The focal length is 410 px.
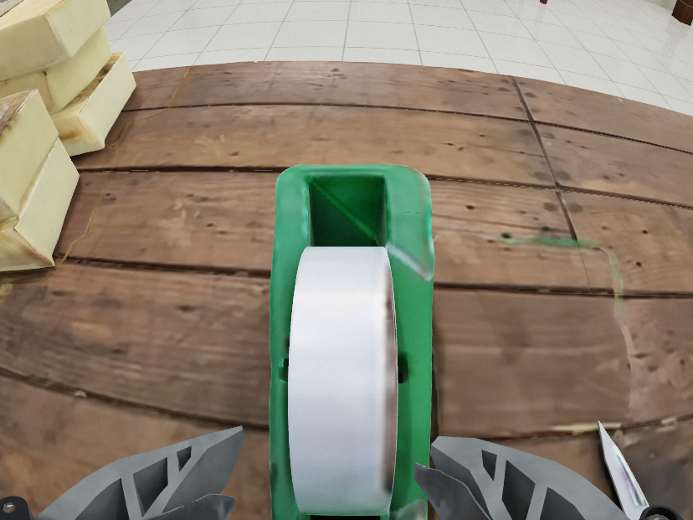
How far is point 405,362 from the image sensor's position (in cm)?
13.7

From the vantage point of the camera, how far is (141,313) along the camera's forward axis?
0.776 feet

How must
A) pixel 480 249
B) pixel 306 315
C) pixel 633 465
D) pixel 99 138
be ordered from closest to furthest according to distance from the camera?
1. pixel 306 315
2. pixel 633 465
3. pixel 480 249
4. pixel 99 138

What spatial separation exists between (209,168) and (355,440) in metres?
0.272

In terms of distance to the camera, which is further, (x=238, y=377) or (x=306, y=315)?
(x=238, y=377)

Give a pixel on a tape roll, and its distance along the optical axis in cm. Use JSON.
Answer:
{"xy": [336, 281], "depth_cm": 11.4}

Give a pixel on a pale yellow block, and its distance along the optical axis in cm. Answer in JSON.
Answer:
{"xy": [94, 107], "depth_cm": 31.9}

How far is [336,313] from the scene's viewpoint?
10.6 cm

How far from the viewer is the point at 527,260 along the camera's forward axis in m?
0.258

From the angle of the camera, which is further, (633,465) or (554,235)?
(554,235)

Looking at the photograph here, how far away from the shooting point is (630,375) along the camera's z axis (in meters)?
0.207

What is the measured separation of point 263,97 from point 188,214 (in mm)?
157

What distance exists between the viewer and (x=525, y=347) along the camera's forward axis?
0.729 ft

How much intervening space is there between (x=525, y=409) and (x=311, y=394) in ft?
0.512

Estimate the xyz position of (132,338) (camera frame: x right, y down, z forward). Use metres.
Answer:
(-0.131, 0.049, 0.226)

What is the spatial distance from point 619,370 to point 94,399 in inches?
12.48

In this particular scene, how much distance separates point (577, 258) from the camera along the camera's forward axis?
0.850 feet

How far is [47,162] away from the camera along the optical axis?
0.846 feet

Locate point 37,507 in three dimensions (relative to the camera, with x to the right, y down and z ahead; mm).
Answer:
(-178, 143, 159)
